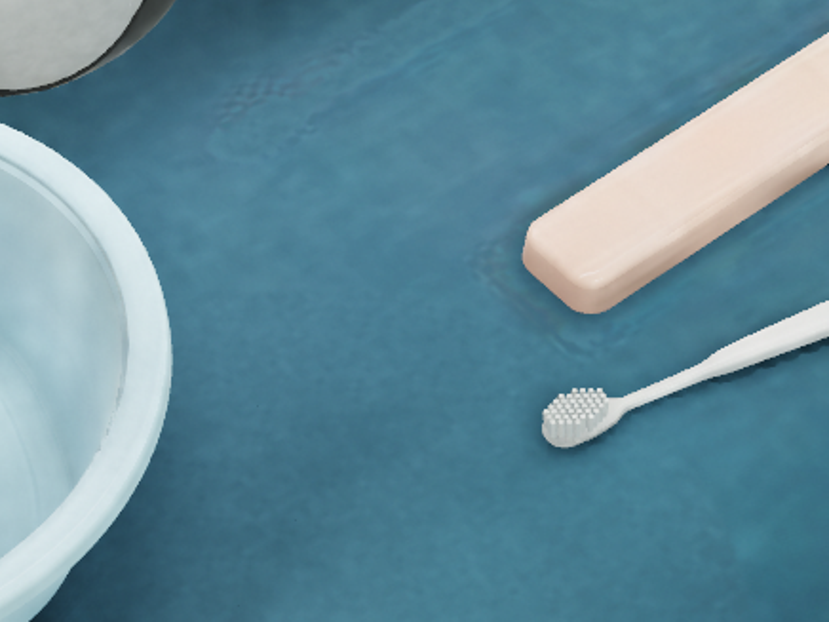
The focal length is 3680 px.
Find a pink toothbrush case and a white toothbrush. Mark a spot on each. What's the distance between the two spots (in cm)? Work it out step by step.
Pink toothbrush case: at (729, 137), depth ≈ 142.7 cm
White toothbrush: at (561, 425), depth ≈ 133.8 cm
Offset in the image plane ≈ 12.6 cm
Depth offset = 142.7 − 133.8 = 8.9 cm
Straight-line distance = √(offset in the image plane² + depth offset²) = √(12.6² + 8.9²) = 15.4 cm
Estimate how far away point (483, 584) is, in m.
1.31
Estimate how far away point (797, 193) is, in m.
1.43
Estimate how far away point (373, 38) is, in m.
1.49
